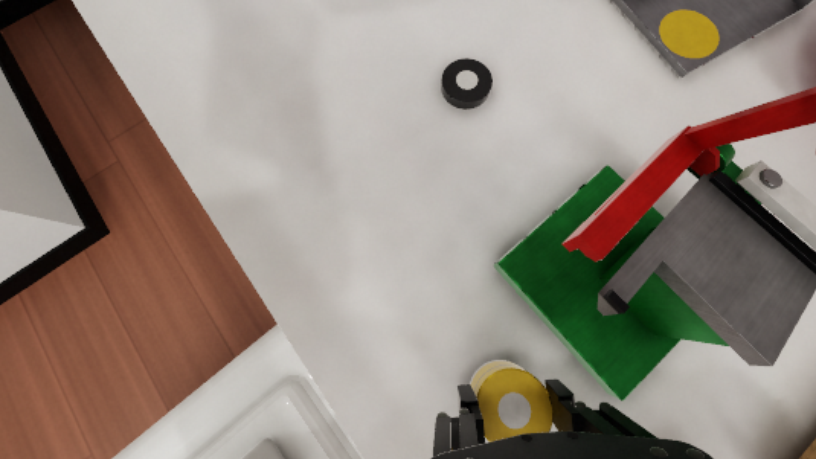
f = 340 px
whats the distance to the rack at x=740, y=0 from the gripper fingers
No need to be exact. Tell me briefly.
Measured from the fingertips, the rack at x=740, y=0 is 14in away.
Does aligning the hand with the lid at x=456, y=83 involve moving right? True or false?
false
In the end effector frame, what up/down move lines me up with the lid at x=456, y=83? No need to be exact. Use a full sentence.
The tool-frame vertical offset from the gripper line to the lid at x=456, y=83 comes out to 8in up.
